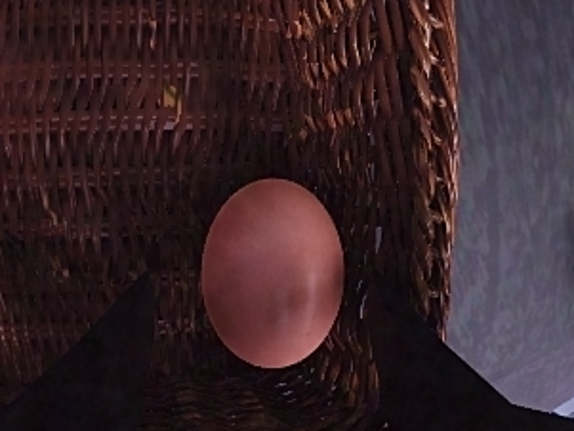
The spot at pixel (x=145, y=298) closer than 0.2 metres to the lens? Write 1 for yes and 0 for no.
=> 1
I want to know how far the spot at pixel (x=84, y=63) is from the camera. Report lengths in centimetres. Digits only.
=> 14.3
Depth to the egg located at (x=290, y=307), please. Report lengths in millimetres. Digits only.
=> 127
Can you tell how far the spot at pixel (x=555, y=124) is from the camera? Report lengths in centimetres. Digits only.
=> 22.6
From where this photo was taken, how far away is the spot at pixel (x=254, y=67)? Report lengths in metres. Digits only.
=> 0.161
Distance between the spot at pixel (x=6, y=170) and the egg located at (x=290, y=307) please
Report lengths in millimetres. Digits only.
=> 102
